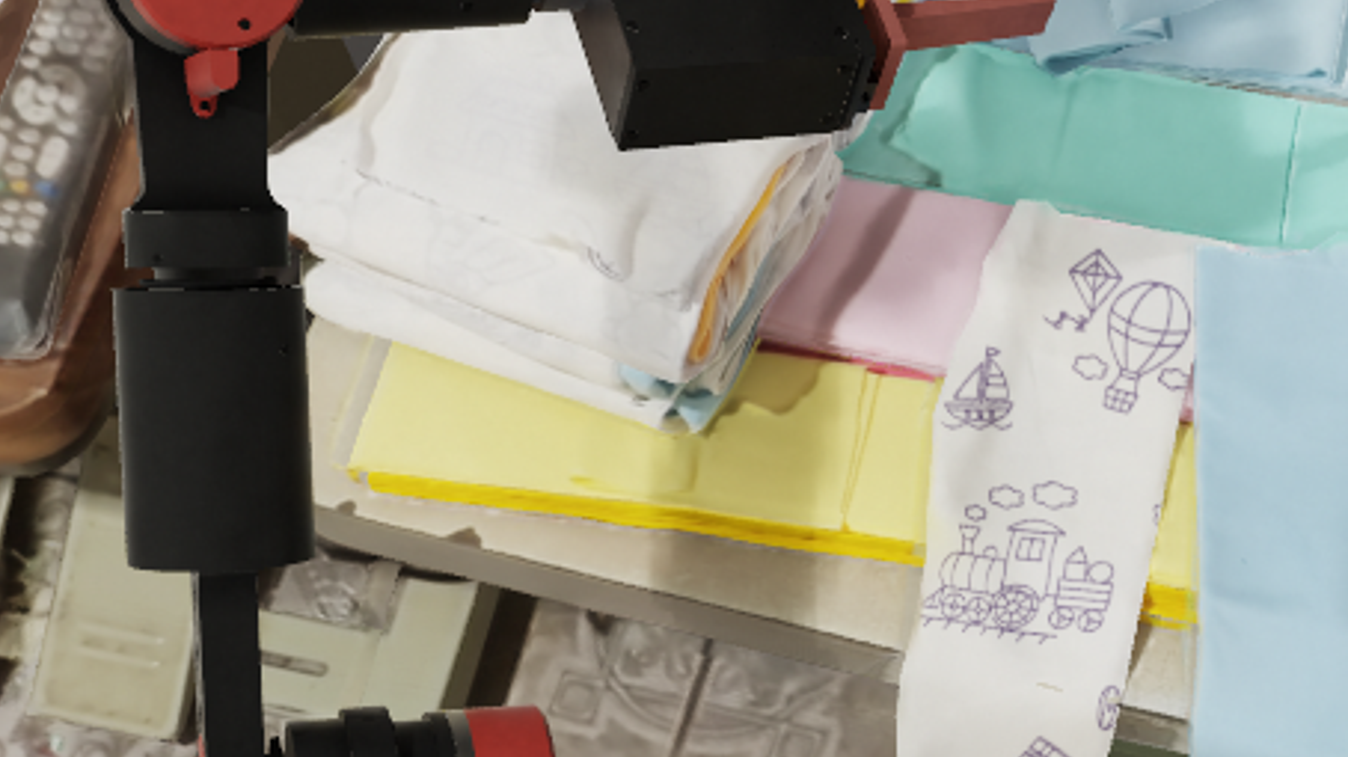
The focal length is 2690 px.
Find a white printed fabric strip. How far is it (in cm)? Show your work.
Location: (1043, 363)
Edges: (929, 478), (1157, 532)
Span in the image = √((1157 − 929)² + (532 − 478)²) = 234 px
True span ≈ 9.9 cm
Depth = focal length × true span / span in the image = 2690 × 9.9 / 234 = 113.8 cm
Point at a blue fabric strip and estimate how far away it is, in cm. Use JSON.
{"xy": [1284, 526], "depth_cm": 113.4}
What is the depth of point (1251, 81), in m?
1.25
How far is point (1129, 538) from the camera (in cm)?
113.4
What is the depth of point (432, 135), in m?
1.12
